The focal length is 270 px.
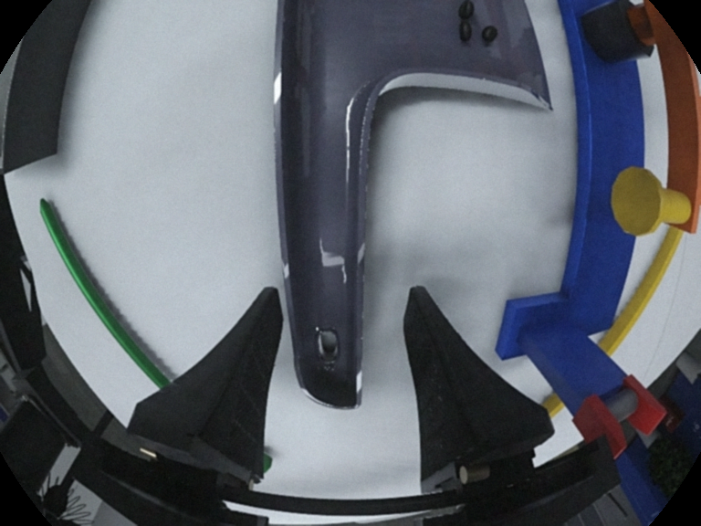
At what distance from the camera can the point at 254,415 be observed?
0.248 feet

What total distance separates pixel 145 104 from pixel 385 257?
135 millimetres

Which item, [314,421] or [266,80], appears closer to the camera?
[266,80]

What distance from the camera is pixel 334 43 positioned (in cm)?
7.9

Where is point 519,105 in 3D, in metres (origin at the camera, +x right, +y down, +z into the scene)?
(0.077, -0.071, 0.093)

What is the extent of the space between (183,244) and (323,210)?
0.231ft

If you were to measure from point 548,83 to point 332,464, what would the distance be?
28.9 centimetres

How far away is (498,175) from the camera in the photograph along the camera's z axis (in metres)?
0.106

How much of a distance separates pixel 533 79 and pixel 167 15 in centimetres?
17.3

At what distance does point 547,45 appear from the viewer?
8.0cm

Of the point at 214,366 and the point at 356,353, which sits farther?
the point at 356,353

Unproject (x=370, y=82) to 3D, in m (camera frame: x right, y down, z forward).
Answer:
(0.007, -0.066, 0.085)

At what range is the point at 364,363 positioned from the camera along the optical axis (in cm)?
13.9

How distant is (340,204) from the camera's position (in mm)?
102

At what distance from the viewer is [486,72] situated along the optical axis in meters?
0.082

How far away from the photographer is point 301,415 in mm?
155

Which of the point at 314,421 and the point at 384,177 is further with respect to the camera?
the point at 314,421
